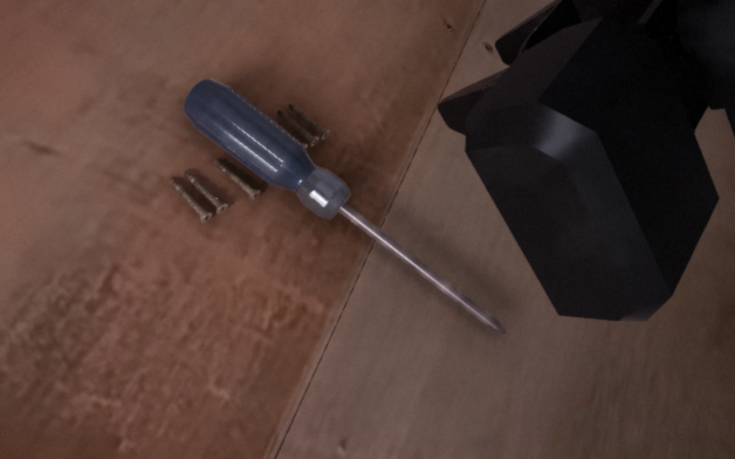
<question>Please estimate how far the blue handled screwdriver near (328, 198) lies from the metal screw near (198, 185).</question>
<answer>6.7 centimetres</answer>
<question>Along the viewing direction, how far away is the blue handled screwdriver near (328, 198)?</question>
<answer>32.5 centimetres</answer>
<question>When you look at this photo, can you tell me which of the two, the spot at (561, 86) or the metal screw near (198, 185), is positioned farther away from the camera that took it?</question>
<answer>The metal screw near (198, 185)</answer>
